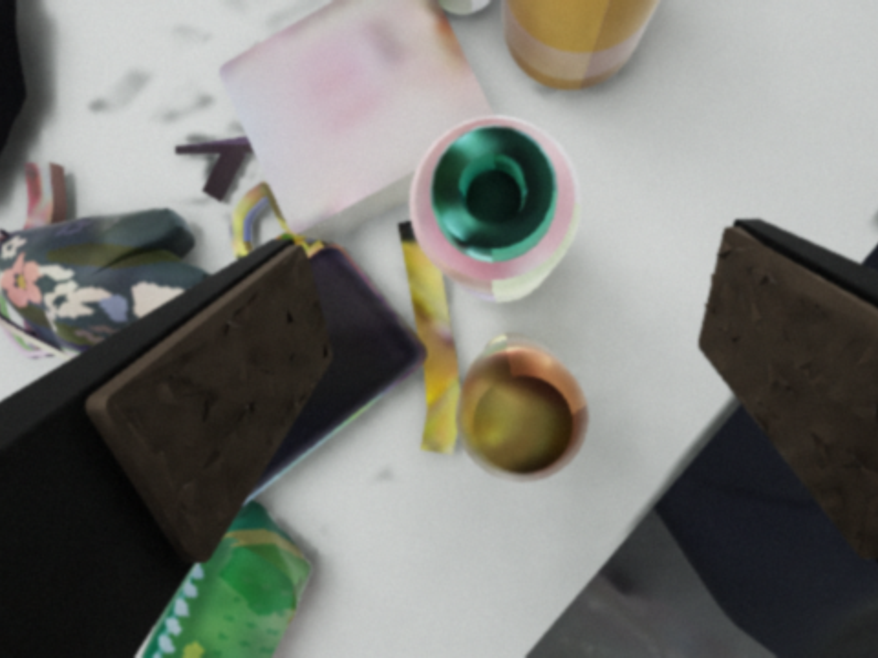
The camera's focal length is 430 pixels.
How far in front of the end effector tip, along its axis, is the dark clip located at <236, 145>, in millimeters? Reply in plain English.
To be level with the dark clip located at <236, 145>, the gripper must still advance 156 mm.

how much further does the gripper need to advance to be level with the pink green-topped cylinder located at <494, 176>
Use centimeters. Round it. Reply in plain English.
Looking down the gripper's axis, the fingertips are behind the pink green-topped cylinder located at <494, 176> by 4 cm.

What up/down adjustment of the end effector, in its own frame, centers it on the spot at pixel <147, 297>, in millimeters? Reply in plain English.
The up/down offset of the spot at pixel <147, 297> from the tool axis, in the gripper's own frame, is 48 mm down.

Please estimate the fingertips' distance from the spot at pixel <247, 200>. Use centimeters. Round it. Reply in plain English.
The distance from the fingertips to the spot at pixel <247, 200> is 19 cm.

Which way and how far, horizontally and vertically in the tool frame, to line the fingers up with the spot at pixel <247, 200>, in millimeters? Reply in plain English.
The sideways and vertical offset from the gripper's axis to the spot at pixel <247, 200> is 125 mm to the left and 13 mm down.

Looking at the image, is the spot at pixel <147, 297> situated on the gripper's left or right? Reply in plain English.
The spot at pixel <147, 297> is positioned to the gripper's left.

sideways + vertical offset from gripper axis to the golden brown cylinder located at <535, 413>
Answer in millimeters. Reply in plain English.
Aligning the claw with the golden brown cylinder located at <535, 413> in the gripper's own frame takes 7 mm to the right and 37 mm down.

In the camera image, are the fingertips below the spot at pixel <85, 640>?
No.

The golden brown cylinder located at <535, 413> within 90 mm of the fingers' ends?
yes

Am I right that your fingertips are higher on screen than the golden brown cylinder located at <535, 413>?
Yes.

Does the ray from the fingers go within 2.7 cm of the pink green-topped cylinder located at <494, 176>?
yes

